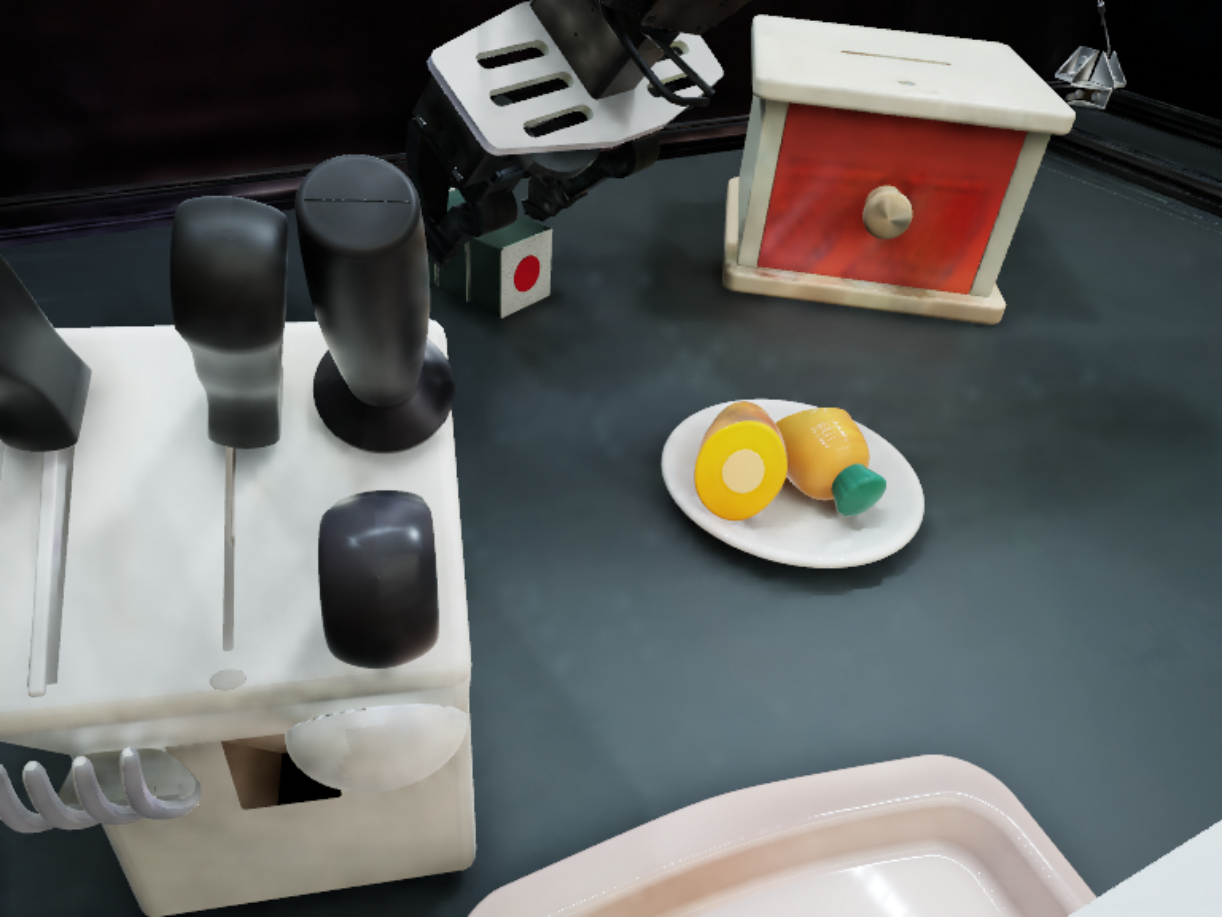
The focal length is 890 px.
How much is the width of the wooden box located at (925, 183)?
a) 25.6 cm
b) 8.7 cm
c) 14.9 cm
c
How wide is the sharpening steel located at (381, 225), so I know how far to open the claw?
1.5 cm.
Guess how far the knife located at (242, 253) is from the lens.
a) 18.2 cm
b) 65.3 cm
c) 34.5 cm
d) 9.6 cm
d
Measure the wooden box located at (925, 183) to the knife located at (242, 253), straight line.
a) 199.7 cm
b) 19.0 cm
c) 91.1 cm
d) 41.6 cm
d
